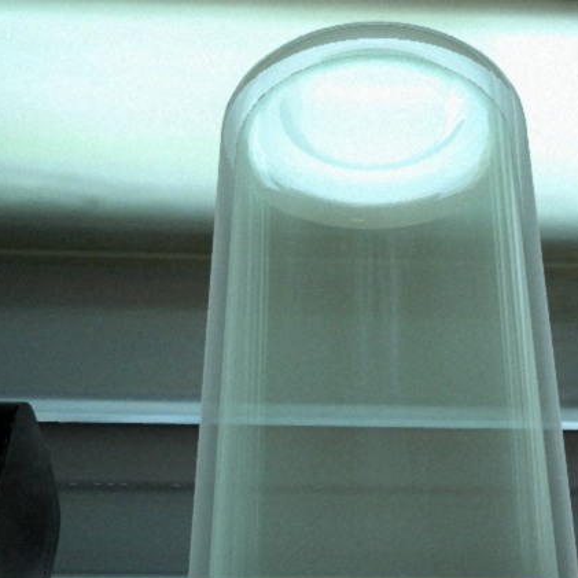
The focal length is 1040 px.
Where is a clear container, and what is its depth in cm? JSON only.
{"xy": [317, 357], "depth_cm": 10.7}
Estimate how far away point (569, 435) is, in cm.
18.8
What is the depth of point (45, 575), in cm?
11.7
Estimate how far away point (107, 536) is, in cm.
17.4
